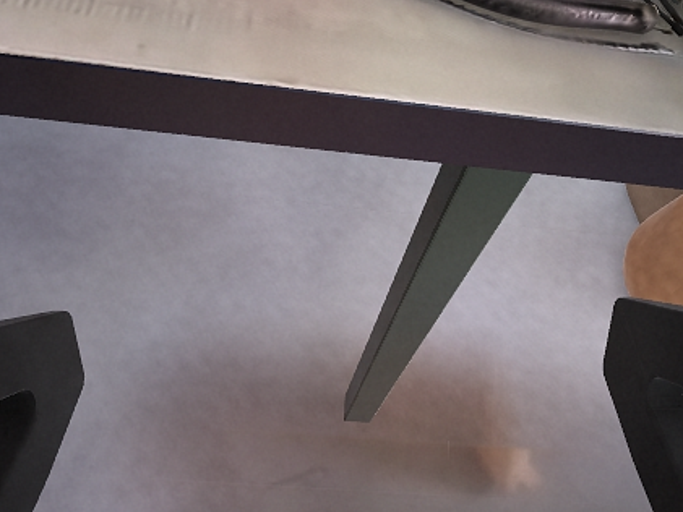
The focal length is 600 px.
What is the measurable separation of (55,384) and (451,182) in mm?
292

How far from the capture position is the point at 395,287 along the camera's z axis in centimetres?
53.0

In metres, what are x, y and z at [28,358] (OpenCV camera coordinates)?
(-0.045, 0.015, 0.087)

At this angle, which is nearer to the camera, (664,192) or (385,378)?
(385,378)

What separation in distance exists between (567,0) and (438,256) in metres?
0.232

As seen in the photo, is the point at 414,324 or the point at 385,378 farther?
the point at 385,378

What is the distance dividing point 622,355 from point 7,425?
93mm

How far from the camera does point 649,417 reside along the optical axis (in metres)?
0.083

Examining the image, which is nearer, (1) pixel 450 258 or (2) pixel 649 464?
(2) pixel 649 464

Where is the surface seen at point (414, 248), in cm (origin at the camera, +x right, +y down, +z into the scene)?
(5.6, -0.6, 45.6)

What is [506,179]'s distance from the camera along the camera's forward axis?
337 millimetres

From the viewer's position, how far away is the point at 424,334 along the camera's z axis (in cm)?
55.7

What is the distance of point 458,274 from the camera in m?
0.445

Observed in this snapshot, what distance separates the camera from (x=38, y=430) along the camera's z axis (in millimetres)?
90

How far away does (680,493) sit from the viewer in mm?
76

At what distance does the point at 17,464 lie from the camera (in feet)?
0.279

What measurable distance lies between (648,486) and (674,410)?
0.012 metres
